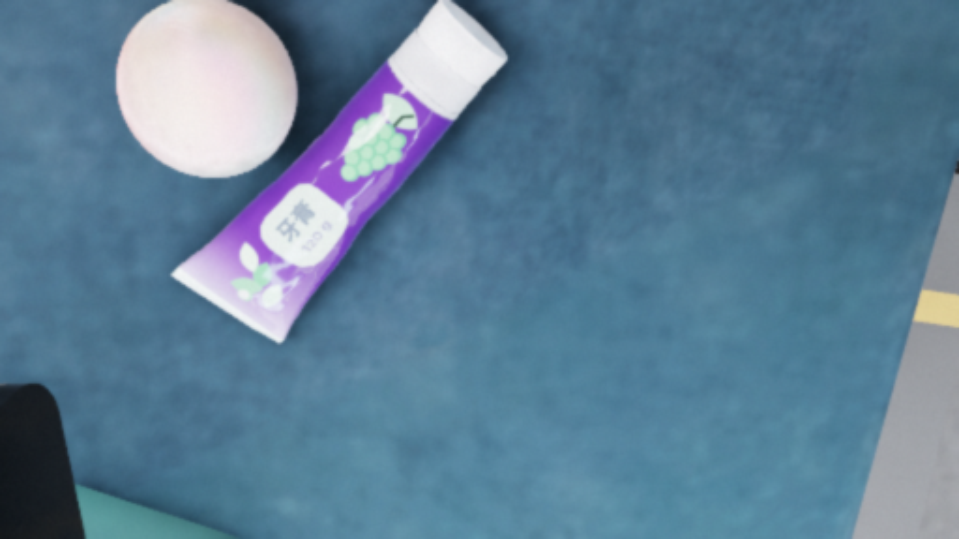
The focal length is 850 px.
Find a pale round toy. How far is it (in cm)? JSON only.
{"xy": [186, 62], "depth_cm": 28.1}
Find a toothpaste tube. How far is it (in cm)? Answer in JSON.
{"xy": [323, 203], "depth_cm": 33.2}
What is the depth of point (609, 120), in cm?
34.6
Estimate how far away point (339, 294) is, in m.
0.38
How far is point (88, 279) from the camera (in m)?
0.37
